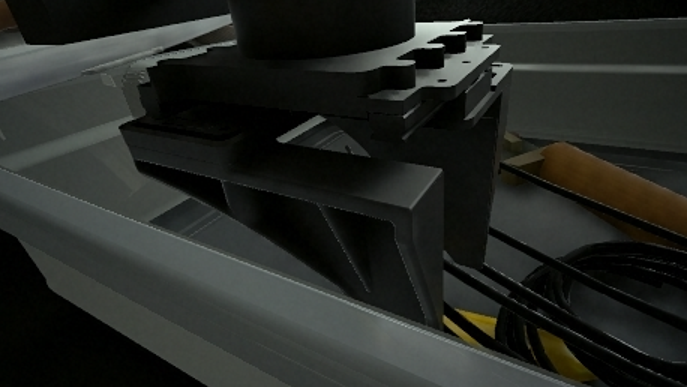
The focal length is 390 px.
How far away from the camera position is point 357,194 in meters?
0.086

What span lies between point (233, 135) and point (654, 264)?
213 millimetres

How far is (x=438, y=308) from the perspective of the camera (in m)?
0.114

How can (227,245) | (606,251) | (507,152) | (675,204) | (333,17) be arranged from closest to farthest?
(333,17) → (606,251) → (675,204) → (227,245) → (507,152)

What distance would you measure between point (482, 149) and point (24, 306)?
336 millimetres

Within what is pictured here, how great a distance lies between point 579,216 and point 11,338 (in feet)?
1.295

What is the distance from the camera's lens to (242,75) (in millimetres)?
104

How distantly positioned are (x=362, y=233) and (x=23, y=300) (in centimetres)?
31.5

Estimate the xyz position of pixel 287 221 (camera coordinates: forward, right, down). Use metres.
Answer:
(0.131, -0.019, 0.009)

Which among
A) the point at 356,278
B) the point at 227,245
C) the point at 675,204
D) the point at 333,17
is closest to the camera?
the point at 333,17

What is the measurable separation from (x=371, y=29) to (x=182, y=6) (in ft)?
0.325

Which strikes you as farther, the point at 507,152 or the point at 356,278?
the point at 507,152

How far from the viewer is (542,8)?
15.89 inches

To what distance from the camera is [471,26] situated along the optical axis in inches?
5.10

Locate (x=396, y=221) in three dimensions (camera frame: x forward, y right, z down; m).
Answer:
(0.081, 0.011, 0.006)

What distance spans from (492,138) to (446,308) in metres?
0.082

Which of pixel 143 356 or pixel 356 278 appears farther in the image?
pixel 143 356

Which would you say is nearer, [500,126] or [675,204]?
[500,126]

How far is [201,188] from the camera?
12.6 cm

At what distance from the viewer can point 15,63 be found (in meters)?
0.229

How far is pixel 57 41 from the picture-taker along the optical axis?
0.129 metres

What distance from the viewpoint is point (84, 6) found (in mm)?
132

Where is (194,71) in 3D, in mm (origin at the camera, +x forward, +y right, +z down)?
(113, -43, -35)
